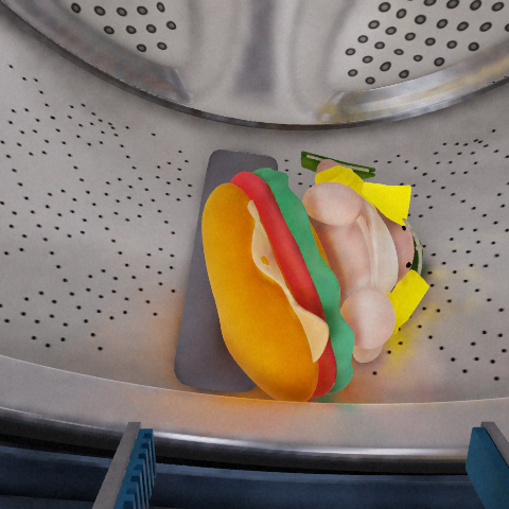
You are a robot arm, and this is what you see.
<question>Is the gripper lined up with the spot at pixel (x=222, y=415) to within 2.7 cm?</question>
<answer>No.</answer>
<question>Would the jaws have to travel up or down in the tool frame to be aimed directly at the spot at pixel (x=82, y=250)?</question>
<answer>Down.</answer>
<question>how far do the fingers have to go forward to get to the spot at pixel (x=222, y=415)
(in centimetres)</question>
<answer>About 8.7 cm.</answer>
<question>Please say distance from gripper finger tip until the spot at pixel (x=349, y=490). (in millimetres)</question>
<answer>About 103 mm.</answer>
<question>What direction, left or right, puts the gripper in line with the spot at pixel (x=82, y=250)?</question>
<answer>Left.</answer>
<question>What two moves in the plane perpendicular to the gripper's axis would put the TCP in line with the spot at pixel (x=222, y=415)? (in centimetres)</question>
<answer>Left 3.3 cm and down 5.6 cm.</answer>
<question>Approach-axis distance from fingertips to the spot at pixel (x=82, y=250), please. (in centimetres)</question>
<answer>About 22.2 cm.</answer>
